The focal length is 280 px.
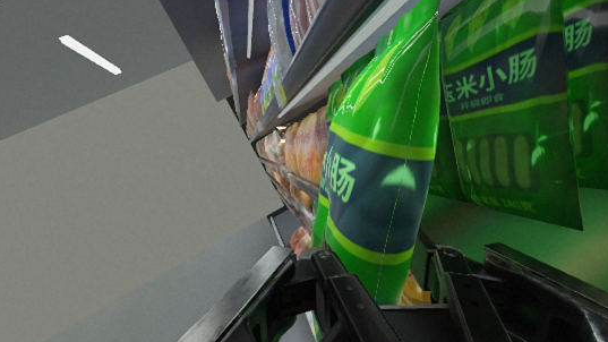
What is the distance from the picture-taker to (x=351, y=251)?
0.369 ft

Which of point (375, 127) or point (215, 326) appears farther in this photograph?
point (375, 127)

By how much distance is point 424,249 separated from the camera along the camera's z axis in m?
0.129

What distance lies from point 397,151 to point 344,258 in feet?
0.167

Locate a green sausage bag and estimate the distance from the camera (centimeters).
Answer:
(390, 164), 9.6 centimeters

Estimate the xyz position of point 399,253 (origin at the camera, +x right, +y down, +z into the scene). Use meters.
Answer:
(0.037, 0.032, 0.107)

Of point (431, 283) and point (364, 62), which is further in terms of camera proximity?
point (364, 62)

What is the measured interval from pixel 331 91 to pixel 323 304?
40.8 centimetres

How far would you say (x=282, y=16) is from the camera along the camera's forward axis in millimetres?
413

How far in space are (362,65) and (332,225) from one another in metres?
0.226

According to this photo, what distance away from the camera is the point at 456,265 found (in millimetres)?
107

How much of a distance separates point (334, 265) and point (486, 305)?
5.2 cm

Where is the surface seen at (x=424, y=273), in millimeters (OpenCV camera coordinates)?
(57, 48, 128)

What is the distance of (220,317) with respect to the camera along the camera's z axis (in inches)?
3.20

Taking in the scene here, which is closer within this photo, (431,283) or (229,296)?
(229,296)

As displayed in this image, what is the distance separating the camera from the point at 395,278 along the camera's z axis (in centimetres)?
11.0

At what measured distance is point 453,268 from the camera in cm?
10.5

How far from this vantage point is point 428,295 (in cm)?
39.6
